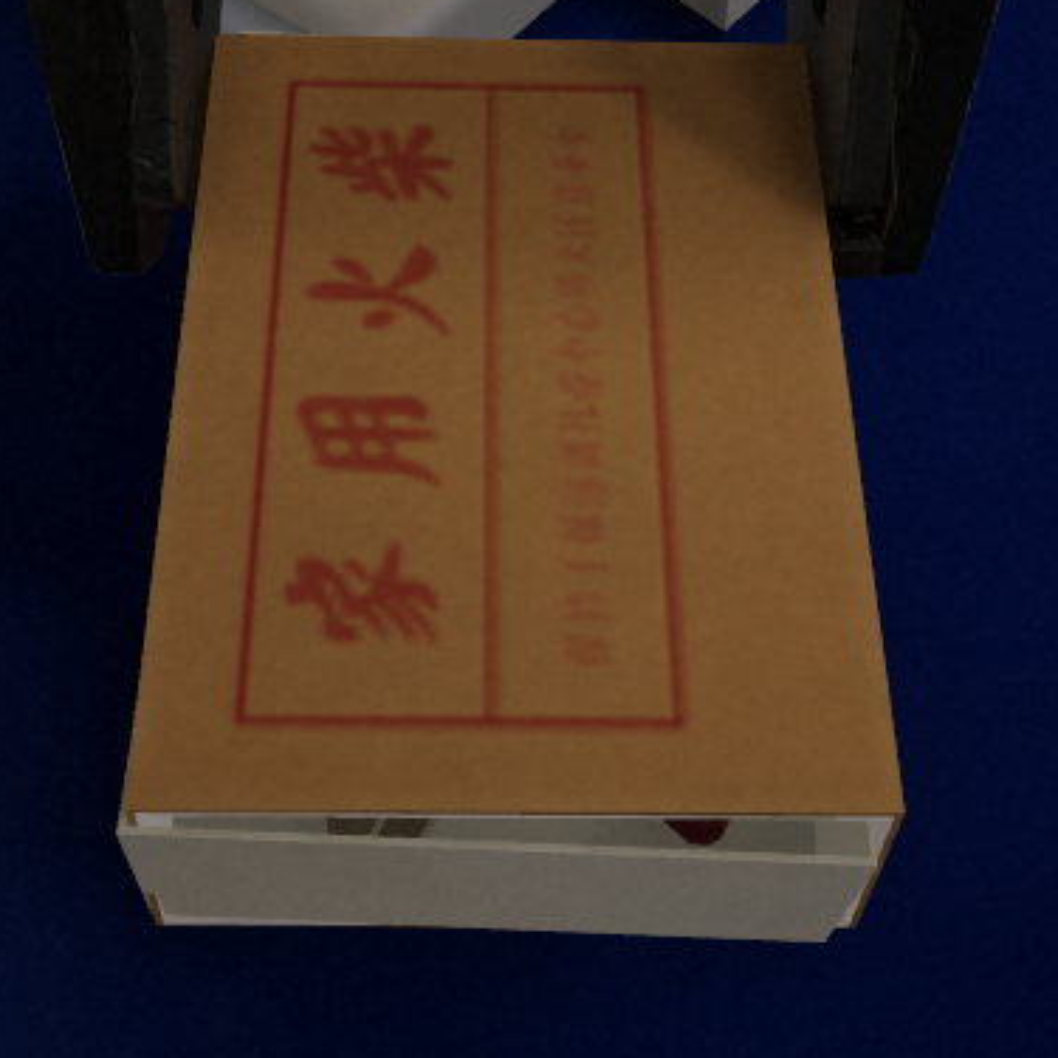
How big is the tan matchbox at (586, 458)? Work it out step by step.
Physical size ≈ 3.6 cm
Endpoints: (172, 409), (863, 491)
Apparent size = √((863 − 172)² + (491 − 409)²) = 696 px
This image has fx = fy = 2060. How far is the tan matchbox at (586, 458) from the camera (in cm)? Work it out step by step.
Distance from the camera = focal length × physical size ÷ apparent size = 2060 × 3.6 ÷ 696 = 10.7 cm
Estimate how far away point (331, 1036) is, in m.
0.140
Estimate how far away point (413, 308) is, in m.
0.112
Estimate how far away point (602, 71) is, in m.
0.124
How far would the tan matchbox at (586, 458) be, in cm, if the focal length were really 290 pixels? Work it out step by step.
Distance from the camera = focal length × physical size ÷ apparent size = 290 × 3.6 ÷ 696 = 1.5 cm
